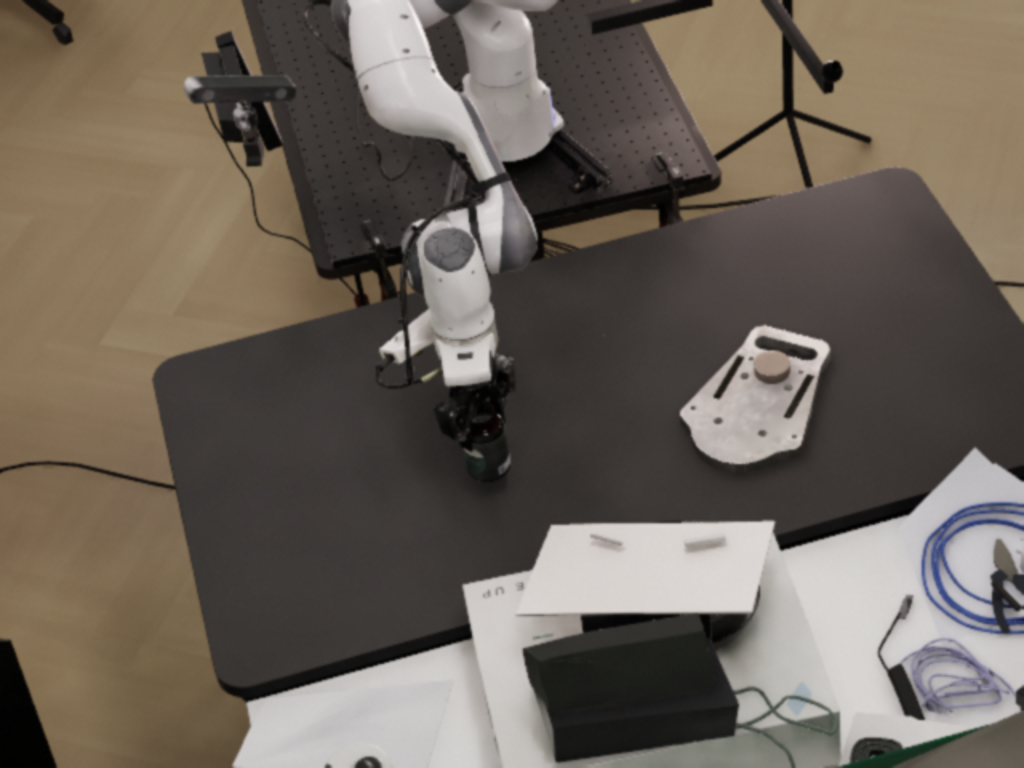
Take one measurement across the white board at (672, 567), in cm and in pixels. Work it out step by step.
True size: about 29.9 cm
Edges: (533, 569), (763, 567)
Size in the image = sqrt((763 - 533)^2 + (569 - 567)^2) = 230 px
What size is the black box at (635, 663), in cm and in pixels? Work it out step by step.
True size: about 22.1 cm
Edges: (529, 682), (708, 651)
Size in the image = sqrt((708 - 529)^2 + (682 - 651)^2) = 182 px
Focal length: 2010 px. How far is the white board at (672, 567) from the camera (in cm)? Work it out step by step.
Depth = focal length * true size / size in the image = 2010 * 29.9 / 230 = 261.3 cm
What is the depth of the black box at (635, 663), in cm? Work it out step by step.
Depth = focal length * true size / size in the image = 2010 * 22.1 / 182 = 244.1 cm
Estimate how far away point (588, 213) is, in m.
3.330
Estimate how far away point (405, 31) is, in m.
2.743
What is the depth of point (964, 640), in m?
2.692
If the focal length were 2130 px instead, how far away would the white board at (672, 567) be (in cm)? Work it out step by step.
Depth = focal length * true size / size in the image = 2130 * 29.9 / 230 = 276.9 cm
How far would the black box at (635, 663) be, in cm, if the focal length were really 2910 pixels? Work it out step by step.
Depth = focal length * true size / size in the image = 2910 * 22.1 / 182 = 353.4 cm
